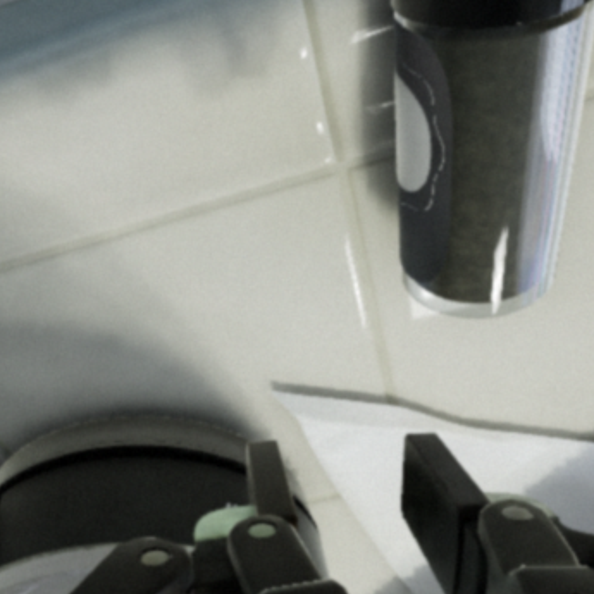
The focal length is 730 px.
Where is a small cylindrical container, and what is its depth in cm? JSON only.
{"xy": [484, 111], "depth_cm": 15.9}
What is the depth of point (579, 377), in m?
0.278
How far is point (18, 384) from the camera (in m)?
0.267
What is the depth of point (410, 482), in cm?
16.3
